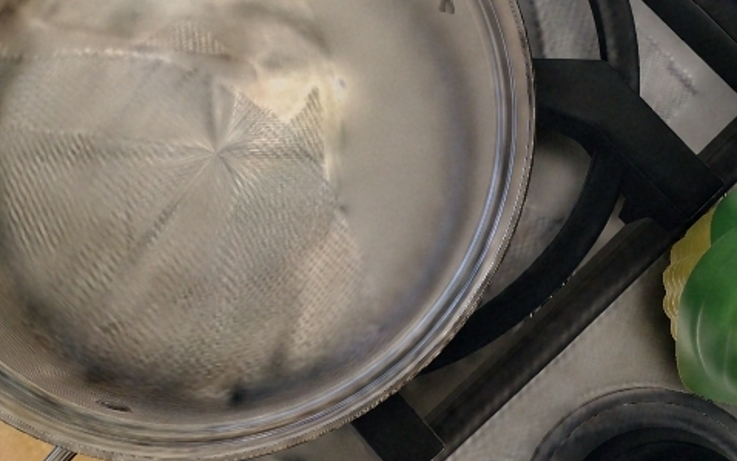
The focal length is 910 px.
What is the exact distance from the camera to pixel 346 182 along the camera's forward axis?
0.15 meters

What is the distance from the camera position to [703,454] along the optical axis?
0.523 feet

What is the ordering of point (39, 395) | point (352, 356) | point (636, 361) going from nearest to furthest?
point (39, 395)
point (352, 356)
point (636, 361)

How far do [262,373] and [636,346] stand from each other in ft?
0.23

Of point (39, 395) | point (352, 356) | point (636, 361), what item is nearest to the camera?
point (39, 395)

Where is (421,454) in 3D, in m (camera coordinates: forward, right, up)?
(0.149, 0.009, -0.036)

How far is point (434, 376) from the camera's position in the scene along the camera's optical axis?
0.17m

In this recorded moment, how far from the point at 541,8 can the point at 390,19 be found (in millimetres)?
39

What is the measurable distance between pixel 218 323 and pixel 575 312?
0.205ft

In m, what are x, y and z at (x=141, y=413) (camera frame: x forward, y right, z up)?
(0.134, -0.034, -0.027)

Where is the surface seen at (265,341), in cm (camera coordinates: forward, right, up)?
(15.1, -1.7, -1.8)

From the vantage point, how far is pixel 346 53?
15.8 cm

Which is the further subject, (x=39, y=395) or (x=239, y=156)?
(x=239, y=156)

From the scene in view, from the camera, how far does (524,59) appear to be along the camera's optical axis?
0.417 feet

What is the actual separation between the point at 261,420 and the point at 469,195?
5.1 cm

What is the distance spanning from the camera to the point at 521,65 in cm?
12.8

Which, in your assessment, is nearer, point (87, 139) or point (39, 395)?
point (39, 395)

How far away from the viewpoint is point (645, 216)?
0.545 ft

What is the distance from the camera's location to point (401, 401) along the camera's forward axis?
0.492ft

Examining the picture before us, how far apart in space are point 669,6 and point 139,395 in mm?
121

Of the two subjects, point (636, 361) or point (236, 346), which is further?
point (636, 361)

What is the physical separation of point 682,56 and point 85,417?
129 mm

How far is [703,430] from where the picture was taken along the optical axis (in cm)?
16.8
